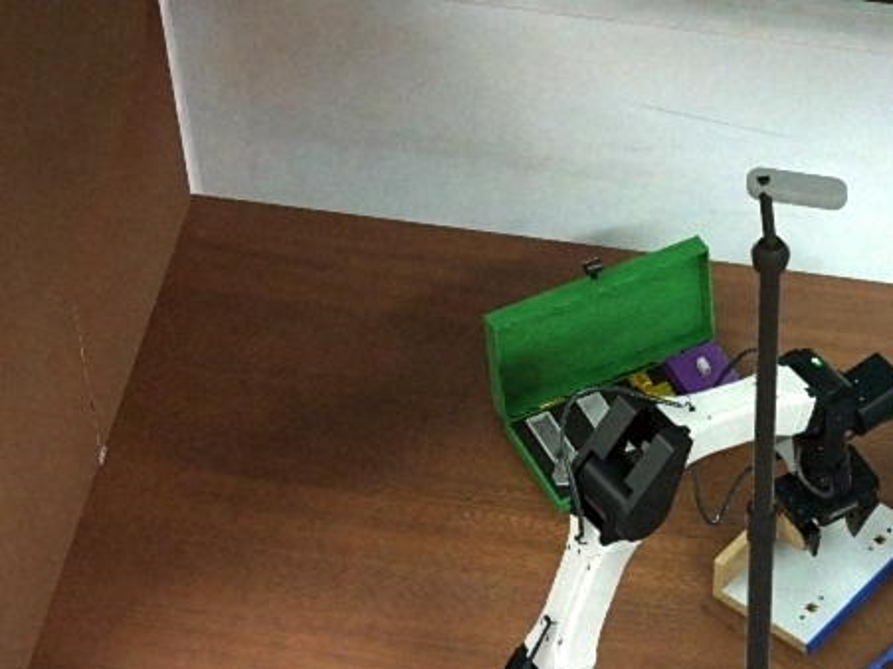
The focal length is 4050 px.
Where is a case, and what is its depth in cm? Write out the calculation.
Position in the image: (618, 301)
Endpoints: (505, 423), (712, 313)
Apparent size = sqrt((712 - 505)**2 + (423 - 313)**2) = 234 px
True size ~ 27.7 cm
Depth = focal length * true size / apparent size = 4050 * 27.7 / 234 = 479.4 cm
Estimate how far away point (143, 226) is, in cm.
461.7
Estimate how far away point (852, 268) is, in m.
4.748
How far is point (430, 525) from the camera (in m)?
4.495
